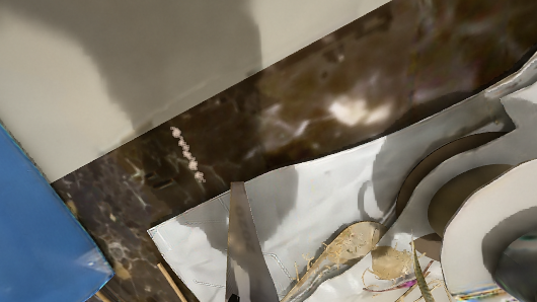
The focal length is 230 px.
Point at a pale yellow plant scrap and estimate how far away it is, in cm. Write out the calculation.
Position in the image: (390, 258)
Opposite edges: (339, 232), (405, 274)
Span in pixels = √((405 − 339)² + (274 − 232)²) = 78 px
True span ≈ 4.9 cm
Depth = focal length × true span / span in pixels = 230 × 4.9 / 78 = 14.4 cm
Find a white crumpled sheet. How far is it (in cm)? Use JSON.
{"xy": [536, 97], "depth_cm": 9.5}
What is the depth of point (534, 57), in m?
0.097
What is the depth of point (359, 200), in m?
0.133
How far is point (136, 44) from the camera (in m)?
0.128
